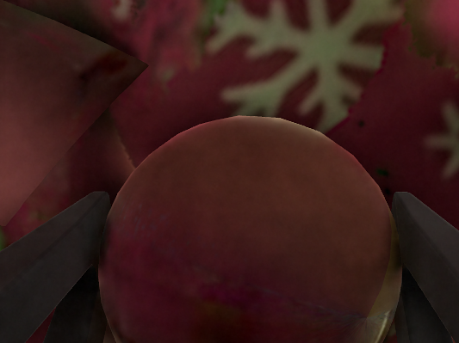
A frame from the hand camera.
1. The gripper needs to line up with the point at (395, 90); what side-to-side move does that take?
2.9 centimetres right
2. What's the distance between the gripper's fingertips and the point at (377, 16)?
around 4.5 centimetres
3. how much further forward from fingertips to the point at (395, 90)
around 1.7 centimetres
